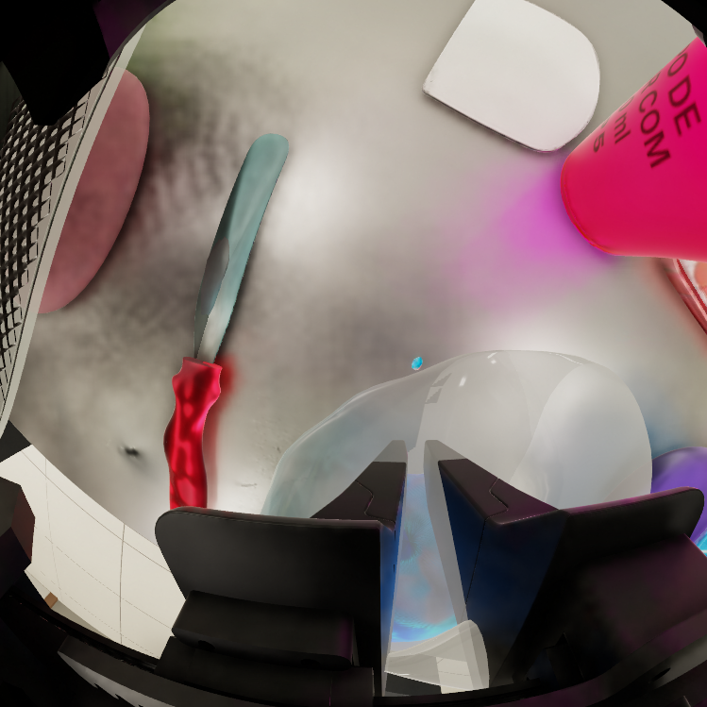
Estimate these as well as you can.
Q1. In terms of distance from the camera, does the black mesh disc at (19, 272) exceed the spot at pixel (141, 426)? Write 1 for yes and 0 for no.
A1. 0

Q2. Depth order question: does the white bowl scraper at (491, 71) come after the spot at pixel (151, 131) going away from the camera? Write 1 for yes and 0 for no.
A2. 0

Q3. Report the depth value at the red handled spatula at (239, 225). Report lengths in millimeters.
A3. About 146 mm

